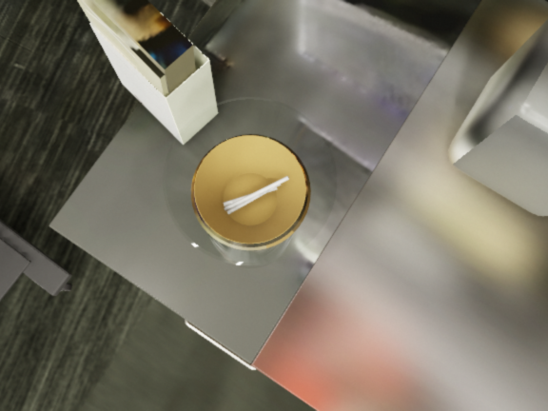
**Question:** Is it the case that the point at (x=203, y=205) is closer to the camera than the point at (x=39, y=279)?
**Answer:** yep

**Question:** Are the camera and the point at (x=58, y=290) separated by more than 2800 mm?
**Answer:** nope

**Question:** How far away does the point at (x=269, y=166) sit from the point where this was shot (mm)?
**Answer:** about 517 mm

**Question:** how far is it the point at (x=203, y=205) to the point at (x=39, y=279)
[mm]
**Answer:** about 1036 mm

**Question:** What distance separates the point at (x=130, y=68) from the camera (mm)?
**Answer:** about 578 mm

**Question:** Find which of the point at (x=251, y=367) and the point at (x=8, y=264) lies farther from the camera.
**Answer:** the point at (x=8, y=264)

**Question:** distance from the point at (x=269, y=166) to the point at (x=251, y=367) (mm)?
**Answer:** about 354 mm

